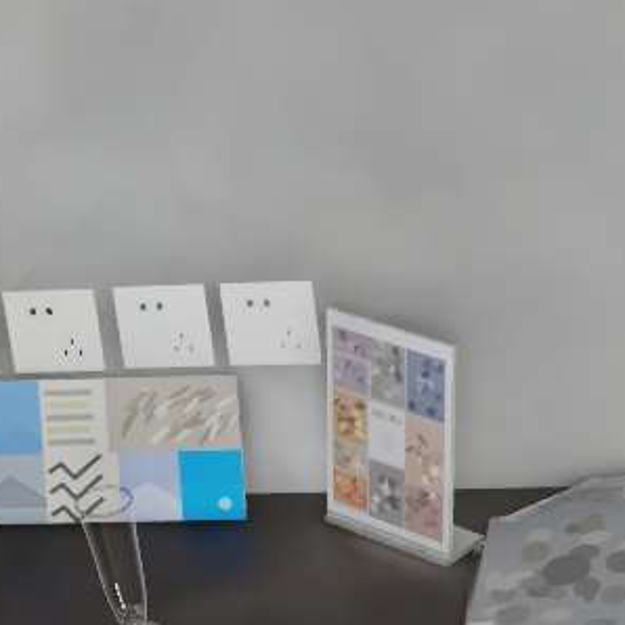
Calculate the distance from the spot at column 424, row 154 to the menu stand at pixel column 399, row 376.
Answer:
20 cm
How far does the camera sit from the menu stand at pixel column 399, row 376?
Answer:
377 cm
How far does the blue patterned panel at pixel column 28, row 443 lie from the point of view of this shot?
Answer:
393 cm
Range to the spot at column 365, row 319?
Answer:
378 cm
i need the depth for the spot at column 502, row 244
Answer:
379 cm
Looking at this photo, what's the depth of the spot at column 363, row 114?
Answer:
374 cm
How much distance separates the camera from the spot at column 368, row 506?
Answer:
385 cm
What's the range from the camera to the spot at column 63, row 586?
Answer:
384 cm
